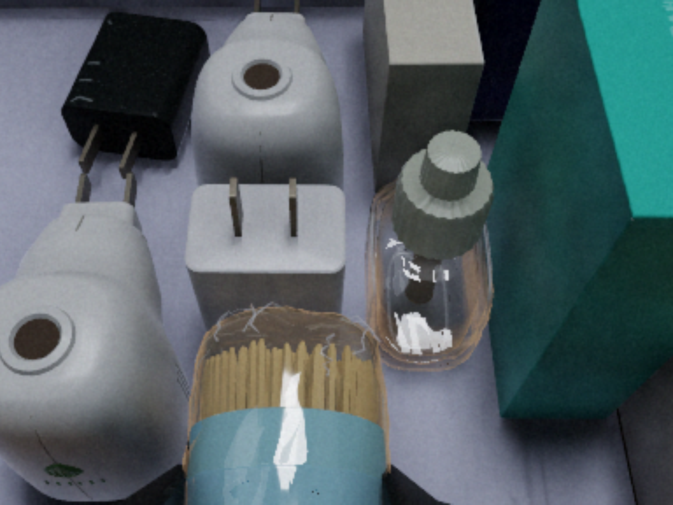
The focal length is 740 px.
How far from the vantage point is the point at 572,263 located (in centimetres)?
13.7

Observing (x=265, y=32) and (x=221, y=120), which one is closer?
(x=221, y=120)

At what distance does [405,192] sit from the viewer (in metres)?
0.16

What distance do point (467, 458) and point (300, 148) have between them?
87 mm

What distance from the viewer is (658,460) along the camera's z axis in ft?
0.56

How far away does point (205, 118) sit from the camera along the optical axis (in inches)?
6.81

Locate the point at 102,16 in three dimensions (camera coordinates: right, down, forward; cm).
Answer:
(-8.5, -8.5, 26.4)

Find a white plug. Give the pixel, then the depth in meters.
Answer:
(70, 418), 0.136 meters

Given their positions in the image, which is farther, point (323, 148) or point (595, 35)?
point (323, 148)

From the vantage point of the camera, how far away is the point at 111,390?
5.47 inches

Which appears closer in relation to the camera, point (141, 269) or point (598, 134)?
point (598, 134)

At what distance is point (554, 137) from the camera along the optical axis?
14.7 cm

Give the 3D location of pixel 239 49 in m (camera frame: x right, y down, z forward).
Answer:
(-0.024, -0.049, 0.179)

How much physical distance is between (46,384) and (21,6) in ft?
0.60

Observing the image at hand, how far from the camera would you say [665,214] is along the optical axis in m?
0.11

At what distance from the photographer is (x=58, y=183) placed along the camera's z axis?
225mm

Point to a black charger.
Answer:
(134, 116)

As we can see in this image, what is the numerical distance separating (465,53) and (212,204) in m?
0.07

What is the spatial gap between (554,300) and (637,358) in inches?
1.02
